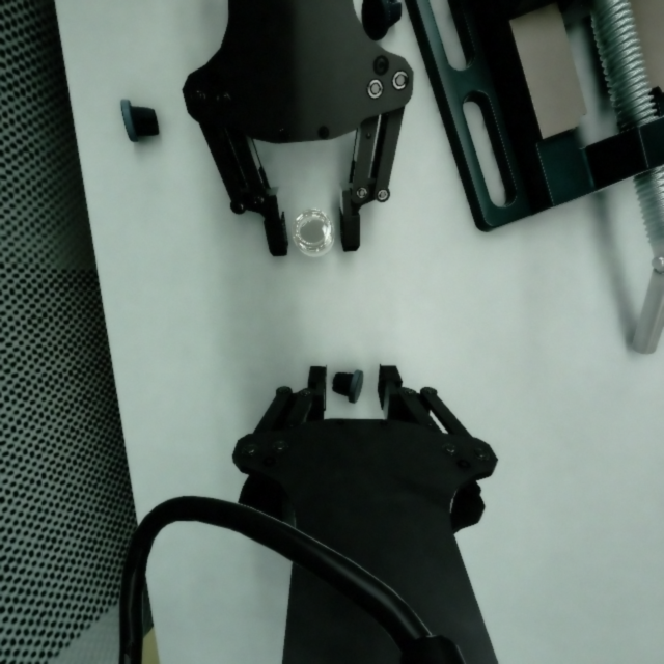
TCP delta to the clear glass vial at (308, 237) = Left 2.4 centimeters, up 7.0 centimeters, forward 3.5 centimeters
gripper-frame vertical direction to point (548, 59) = Up
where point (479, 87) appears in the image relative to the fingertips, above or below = Above
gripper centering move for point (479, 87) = Right 6.5 centimeters, up 14.2 centimeters
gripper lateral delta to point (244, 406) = Left 6.3 centimeters
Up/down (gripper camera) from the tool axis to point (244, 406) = Down
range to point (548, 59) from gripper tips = 17.7 centimeters
